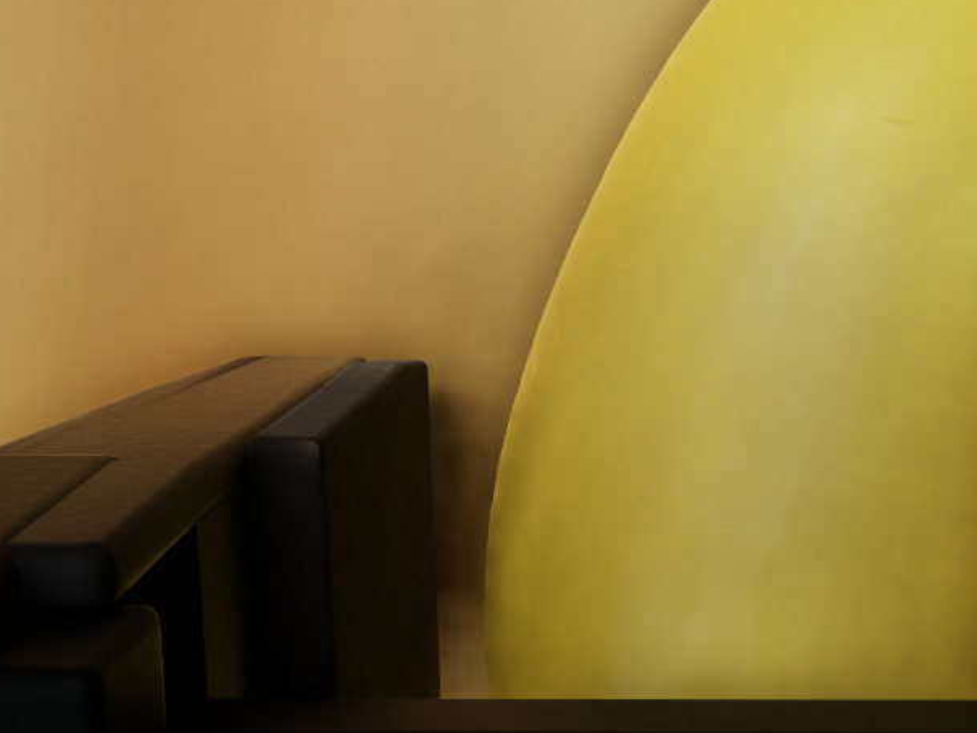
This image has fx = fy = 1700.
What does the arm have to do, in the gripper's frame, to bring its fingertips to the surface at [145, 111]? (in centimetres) Go 4.3 cm to the left, 2.7 cm up and 0.8 cm forward.
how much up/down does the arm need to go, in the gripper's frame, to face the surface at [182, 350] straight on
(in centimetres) You need 1.0 cm up.
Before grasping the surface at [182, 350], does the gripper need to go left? yes
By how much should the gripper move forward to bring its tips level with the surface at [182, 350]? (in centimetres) It's 0.8 cm.
